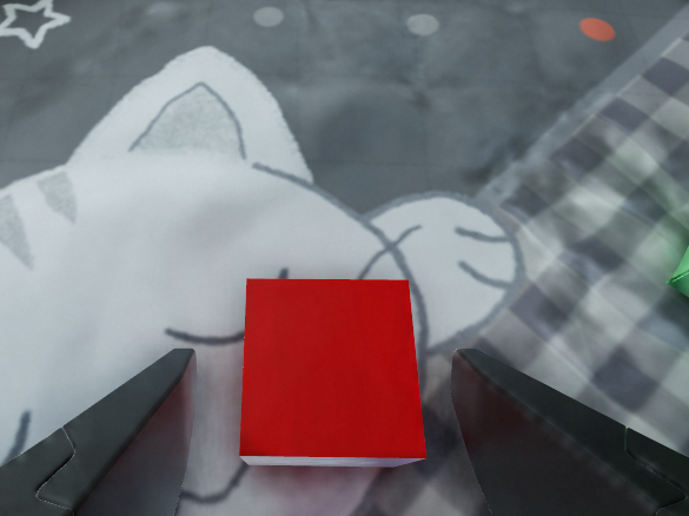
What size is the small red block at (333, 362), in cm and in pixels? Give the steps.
Physical size ~ 3.2 cm
Opposite edges: (332, 466), (334, 279)
Apparent size = sqrt((334 - 332)**2 + (466 - 279)**2) = 187 px
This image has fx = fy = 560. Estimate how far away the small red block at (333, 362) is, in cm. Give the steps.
Depth = focal length * physical size / apparent size = 560 * 3.2 / 187 = 9.6 cm
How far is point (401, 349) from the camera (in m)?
0.10
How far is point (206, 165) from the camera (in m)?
0.15
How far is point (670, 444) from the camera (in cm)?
11.4
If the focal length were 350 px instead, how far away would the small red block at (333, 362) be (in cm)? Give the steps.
Depth = focal length * physical size / apparent size = 350 * 3.2 / 187 = 6.0 cm
